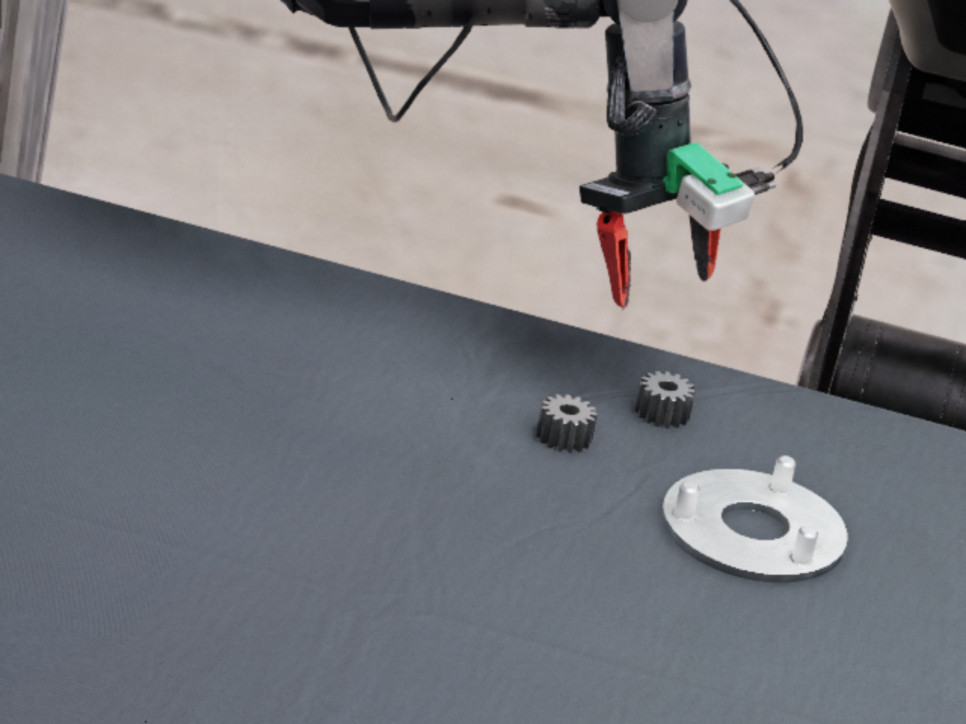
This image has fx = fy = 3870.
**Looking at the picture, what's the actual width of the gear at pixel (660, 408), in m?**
about 0.04 m

